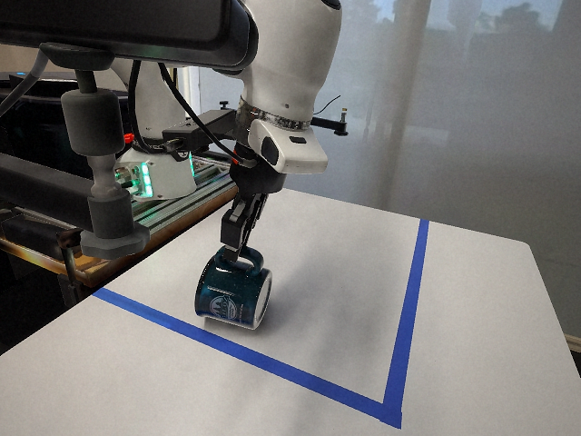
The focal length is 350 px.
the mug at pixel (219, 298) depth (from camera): 20.1 in
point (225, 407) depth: 17.2 in
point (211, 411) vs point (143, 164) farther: point (143, 164)
